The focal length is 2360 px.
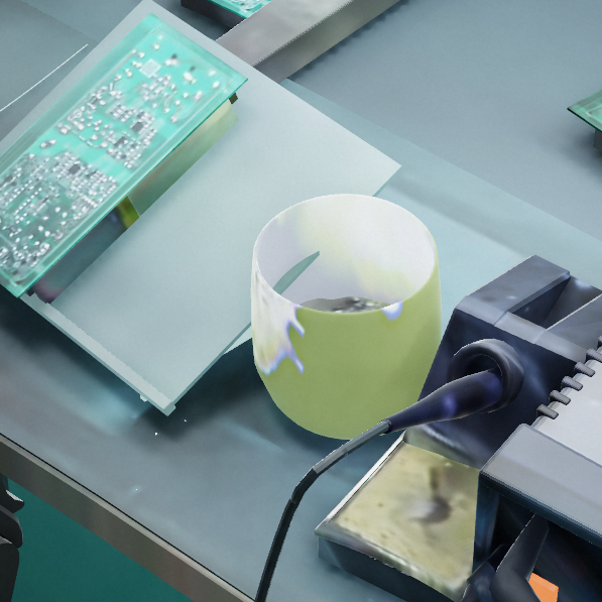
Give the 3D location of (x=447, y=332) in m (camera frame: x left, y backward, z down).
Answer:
(-0.074, -1.192, 0.016)

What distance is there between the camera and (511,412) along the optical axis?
1176 mm

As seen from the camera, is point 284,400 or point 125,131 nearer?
point 284,400

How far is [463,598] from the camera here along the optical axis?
1.10 meters

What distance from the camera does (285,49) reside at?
146.9cm

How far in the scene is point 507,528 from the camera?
111.5 cm

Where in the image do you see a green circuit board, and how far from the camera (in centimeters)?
[41,215], 129.9 centimeters

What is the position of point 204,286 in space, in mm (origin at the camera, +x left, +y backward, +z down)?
(52, -1274, -8)

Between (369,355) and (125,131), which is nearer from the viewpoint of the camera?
(369,355)

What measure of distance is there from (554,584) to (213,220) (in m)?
0.30

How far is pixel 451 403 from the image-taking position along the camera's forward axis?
111.9 cm

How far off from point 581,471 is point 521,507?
0.04 m

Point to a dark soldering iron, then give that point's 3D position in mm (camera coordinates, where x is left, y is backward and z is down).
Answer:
[456, 398], at (-74, -1123, 47)

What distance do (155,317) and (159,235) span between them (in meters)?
0.05

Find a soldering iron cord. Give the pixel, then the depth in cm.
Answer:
(290,510), 105.8 cm

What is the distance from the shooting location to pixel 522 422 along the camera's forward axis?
3.847 ft

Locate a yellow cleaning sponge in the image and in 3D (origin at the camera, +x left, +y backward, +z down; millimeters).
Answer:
(434,540), at (-65, -1158, 118)

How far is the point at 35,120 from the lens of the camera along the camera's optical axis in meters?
1.37

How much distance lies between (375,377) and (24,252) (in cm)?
21.8

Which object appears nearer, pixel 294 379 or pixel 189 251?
pixel 294 379

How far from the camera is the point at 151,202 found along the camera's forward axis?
1.31 meters
